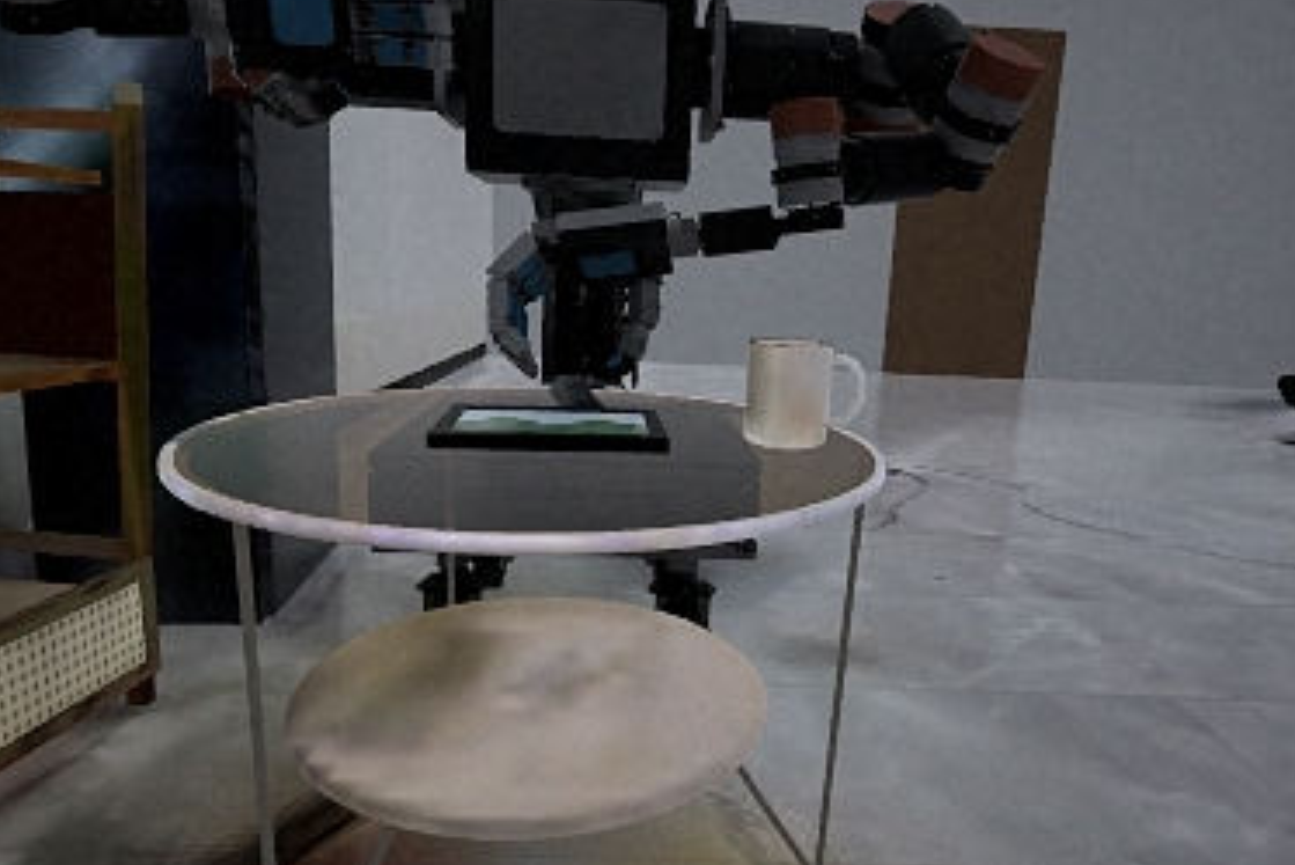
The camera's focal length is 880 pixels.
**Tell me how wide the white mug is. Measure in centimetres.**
approx. 10.6 centimetres

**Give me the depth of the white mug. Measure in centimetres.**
approx. 78.3 centimetres

